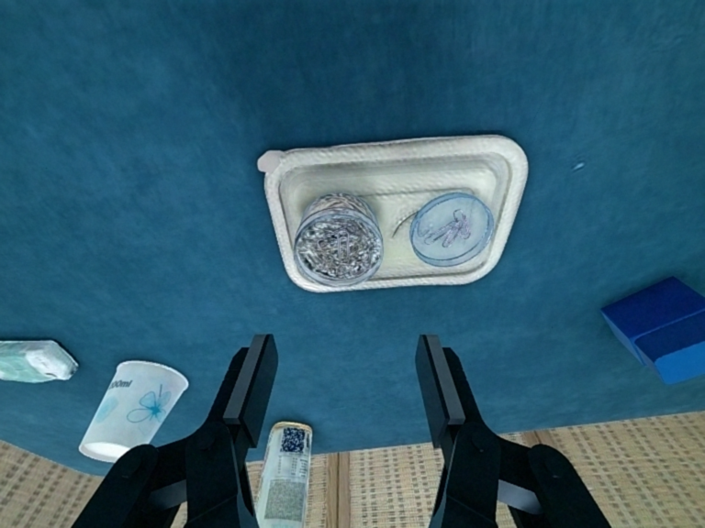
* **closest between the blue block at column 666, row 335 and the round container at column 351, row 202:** the round container
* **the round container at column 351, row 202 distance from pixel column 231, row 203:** 9 cm
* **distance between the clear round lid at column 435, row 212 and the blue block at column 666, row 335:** 23 cm
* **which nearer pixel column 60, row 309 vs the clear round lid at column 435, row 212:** the clear round lid at column 435, row 212
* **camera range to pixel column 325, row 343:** 31 cm
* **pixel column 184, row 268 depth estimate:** 24 cm
